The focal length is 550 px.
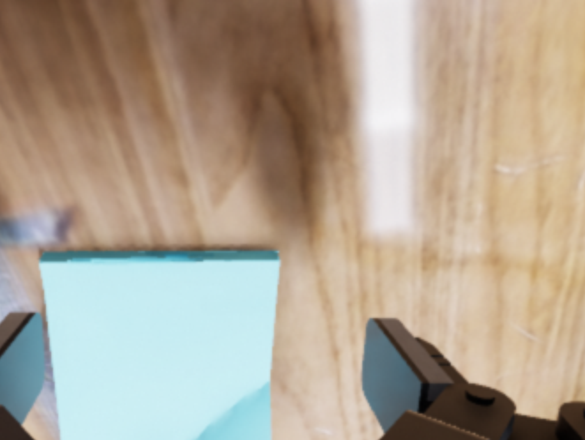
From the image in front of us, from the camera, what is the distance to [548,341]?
0.730 ft

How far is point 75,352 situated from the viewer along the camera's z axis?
0.585 feet

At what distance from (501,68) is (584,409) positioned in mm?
93

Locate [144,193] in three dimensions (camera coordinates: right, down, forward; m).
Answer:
(-0.046, -0.008, 0.163)

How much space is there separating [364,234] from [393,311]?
0.122 ft

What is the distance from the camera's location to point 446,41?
15.3cm

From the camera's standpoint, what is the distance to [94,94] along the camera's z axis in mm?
145

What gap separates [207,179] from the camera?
6.45 inches

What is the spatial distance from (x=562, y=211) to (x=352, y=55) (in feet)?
0.291

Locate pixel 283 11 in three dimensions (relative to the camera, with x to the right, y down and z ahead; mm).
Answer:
(-3, -52, 142)

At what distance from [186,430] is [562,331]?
145 millimetres

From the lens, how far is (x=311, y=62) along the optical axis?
0.150 m

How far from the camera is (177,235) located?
17.3 centimetres

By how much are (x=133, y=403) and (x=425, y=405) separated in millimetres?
116

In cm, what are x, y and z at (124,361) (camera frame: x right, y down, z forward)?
(-5.9, 4.9, 18.3)

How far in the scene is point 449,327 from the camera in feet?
0.694

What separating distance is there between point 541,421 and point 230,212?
0.324ft

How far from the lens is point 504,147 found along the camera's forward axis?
17.3cm
